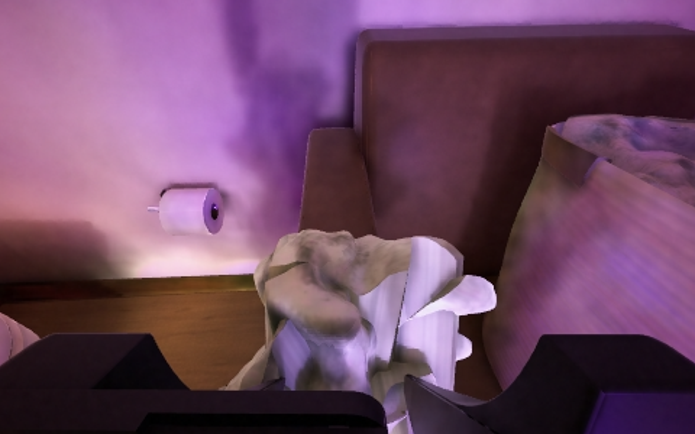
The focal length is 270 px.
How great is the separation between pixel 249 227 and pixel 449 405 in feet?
2.654

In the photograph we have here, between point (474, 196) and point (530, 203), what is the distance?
12.2cm

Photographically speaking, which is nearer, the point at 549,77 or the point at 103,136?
the point at 549,77

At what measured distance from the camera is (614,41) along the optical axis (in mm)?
407

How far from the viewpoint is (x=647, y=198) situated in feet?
0.693

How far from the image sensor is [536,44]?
0.400 m

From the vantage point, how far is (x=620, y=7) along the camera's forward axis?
0.481 metres

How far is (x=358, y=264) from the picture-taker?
0.561 ft

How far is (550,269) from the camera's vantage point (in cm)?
30.3

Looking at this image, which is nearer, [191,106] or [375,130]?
[375,130]

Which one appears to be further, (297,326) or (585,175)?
(585,175)

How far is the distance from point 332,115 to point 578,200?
0.462 metres

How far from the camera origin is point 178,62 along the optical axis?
50.0 cm

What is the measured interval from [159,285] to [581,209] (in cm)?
122.7

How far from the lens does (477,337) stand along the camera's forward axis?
1.552 ft

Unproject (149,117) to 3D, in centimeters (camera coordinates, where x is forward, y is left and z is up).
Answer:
(56.9, 42.9, 21.5)

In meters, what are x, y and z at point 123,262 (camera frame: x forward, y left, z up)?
(0.905, 0.768, -0.155)
